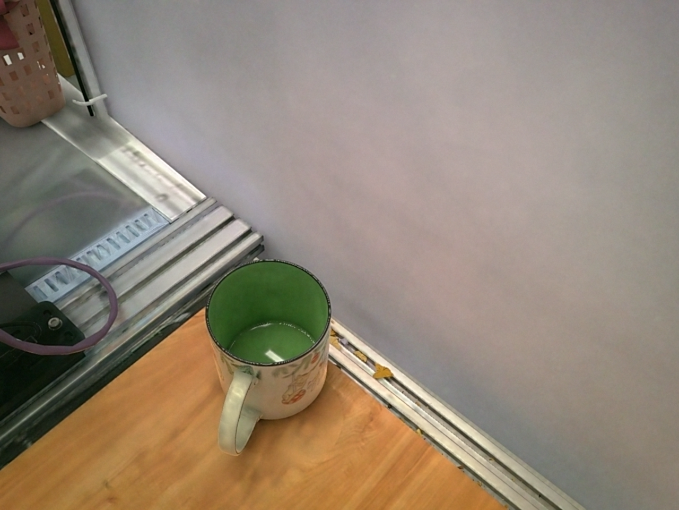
Input: The container near (x=254, y=358) — depth (cm)? A rough figure will do.
Output: 52
Input: The spot at pixel (x=298, y=365) — depth (cm)? A rough figure will do.
Output: 42
Input: The spot at pixel (x=303, y=283) — depth (cm)? A rough figure will do.
Output: 48
Input: The spot at pixel (x=203, y=348) — depth (cm)? A rough figure will do.
Output: 54
